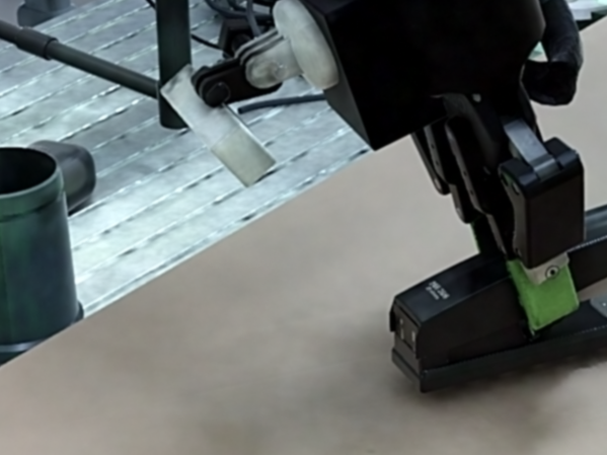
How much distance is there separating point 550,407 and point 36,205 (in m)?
0.418

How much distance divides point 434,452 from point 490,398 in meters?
0.049

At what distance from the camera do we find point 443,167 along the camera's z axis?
0.992 metres

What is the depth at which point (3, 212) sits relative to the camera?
51.62 inches

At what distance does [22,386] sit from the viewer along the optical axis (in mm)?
1036

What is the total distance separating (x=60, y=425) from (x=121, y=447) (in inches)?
1.33

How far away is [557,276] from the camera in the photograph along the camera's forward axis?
0.996 m

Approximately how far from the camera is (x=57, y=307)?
1.350 meters

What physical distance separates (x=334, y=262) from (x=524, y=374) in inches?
5.52

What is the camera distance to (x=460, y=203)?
1007 mm

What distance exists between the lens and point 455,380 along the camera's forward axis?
100.3 cm

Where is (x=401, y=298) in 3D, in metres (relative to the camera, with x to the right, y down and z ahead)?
(0.042, 0.030, 1.006)

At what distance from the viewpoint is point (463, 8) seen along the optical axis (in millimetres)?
910

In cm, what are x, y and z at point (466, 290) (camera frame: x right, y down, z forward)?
(6.9, 2.6, 99.6)

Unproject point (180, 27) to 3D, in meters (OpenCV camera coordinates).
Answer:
(-0.080, -0.130, 1.541)

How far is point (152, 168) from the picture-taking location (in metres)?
1.585

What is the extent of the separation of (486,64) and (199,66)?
83.7 cm
